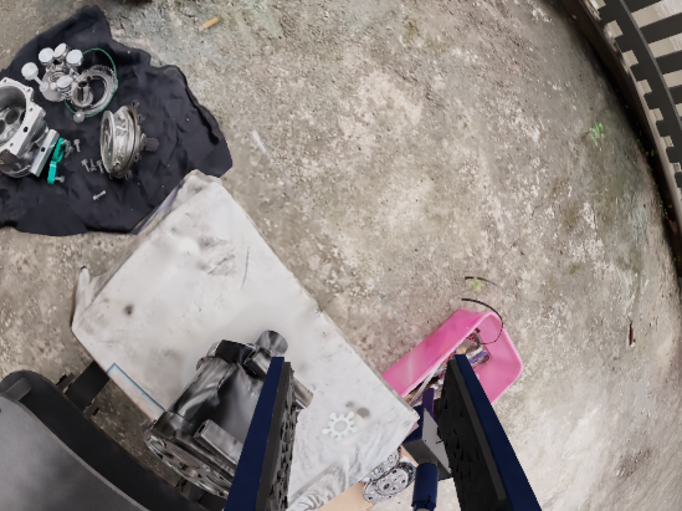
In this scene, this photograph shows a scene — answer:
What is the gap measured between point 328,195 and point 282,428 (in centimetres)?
68.0

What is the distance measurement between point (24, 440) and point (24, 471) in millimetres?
55

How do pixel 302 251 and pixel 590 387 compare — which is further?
pixel 590 387

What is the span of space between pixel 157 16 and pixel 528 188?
99.7 centimetres

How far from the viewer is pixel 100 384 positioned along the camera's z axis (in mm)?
517

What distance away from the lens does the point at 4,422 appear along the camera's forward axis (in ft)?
0.936

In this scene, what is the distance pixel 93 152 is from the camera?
599 mm

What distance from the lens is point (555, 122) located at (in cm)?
91.7

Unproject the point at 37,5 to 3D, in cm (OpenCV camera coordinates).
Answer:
(-70.7, -57.8, 51.2)

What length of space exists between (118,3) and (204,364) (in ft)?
2.559

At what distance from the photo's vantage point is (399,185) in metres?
0.787

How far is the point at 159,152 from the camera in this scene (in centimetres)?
63.8

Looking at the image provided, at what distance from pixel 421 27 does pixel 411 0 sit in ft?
0.274

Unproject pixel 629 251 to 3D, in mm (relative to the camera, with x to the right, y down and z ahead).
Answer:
(1051, -10, 1067)

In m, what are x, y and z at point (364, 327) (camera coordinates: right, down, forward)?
(0.051, 0.155, 0.787)

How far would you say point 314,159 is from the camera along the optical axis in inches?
28.79

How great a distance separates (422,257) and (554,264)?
17.65 inches

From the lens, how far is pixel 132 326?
43.2 centimetres

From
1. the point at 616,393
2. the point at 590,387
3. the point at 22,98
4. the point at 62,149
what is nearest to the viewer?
the point at 22,98

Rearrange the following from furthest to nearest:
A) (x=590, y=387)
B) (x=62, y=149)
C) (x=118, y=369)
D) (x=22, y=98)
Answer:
(x=590, y=387)
(x=62, y=149)
(x=22, y=98)
(x=118, y=369)

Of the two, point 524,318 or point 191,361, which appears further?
point 524,318

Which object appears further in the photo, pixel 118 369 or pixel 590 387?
pixel 590 387

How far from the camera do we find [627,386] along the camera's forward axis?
1150 mm
